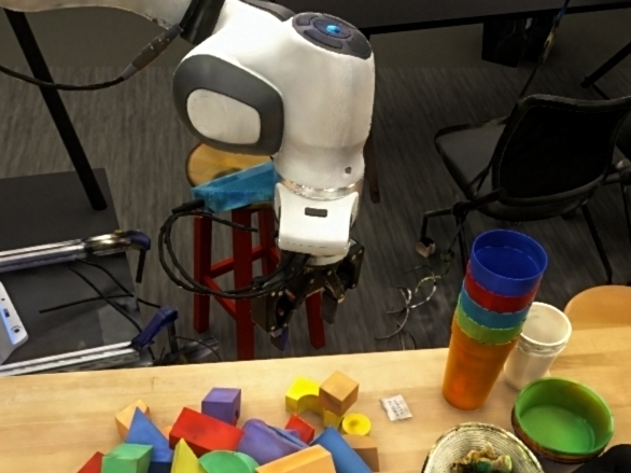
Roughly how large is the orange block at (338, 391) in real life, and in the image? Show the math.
Real span ~ 5.1 cm
Opposite edges: (327, 410), (348, 377)
Span in the image = sqrt((348 - 327)**2 + (410 - 377)**2) = 39 px
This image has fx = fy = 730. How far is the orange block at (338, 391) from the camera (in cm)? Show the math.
Distance from the camera = focal length * real span / span in the image = 730 * 5.1 / 39 = 95.5 cm
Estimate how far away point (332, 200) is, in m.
0.679
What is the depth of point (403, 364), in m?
1.059
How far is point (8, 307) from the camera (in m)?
1.211
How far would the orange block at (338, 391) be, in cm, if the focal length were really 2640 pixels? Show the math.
Distance from the camera = focal length * real span / span in the image = 2640 * 5.1 / 39 = 345.2 cm
